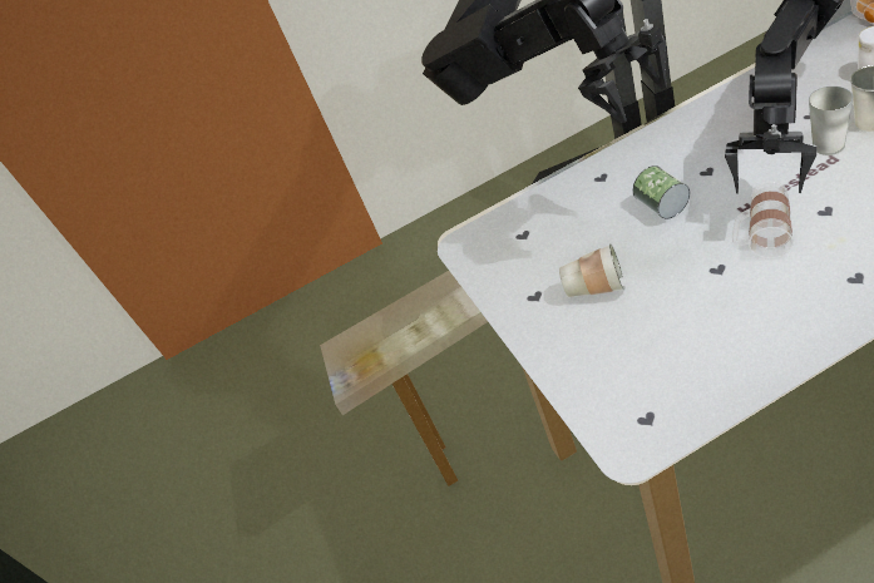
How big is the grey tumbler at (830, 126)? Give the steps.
Real size ≈ 12.6 cm
Opposite edges: (830, 86), (830, 155)
Apparent size = 155 − 86 = 69 px
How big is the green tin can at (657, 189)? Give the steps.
Real size ≈ 10.5 cm
Opposite edges: (637, 176), (684, 208)
Apparent size = √((684 − 637)² + (208 − 176)²) = 57 px
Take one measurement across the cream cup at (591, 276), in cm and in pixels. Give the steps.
Real size ≈ 7.3 cm
Opposite edges: (584, 254), (597, 294)
Apparent size = √((597 − 584)² + (294 − 254)²) = 42 px
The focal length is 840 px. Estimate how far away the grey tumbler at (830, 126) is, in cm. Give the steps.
Depth = focal length × real size / apparent size = 840 × 12.6 / 69 = 153.4 cm
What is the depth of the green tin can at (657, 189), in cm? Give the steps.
Depth = focal length × real size / apparent size = 840 × 10.5 / 57 = 154.7 cm
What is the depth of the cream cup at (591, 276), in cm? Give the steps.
Depth = focal length × real size / apparent size = 840 × 7.3 / 42 = 146.0 cm
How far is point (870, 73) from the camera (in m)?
1.564
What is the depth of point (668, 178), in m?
1.536
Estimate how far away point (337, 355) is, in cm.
187.3
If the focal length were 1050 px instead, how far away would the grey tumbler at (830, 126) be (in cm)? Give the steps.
Depth = focal length × real size / apparent size = 1050 × 12.6 / 69 = 191.7 cm
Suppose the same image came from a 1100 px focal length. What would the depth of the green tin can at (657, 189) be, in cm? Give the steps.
Depth = focal length × real size / apparent size = 1100 × 10.5 / 57 = 202.6 cm
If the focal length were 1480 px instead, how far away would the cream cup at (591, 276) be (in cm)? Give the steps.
Depth = focal length × real size / apparent size = 1480 × 7.3 / 42 = 257.2 cm
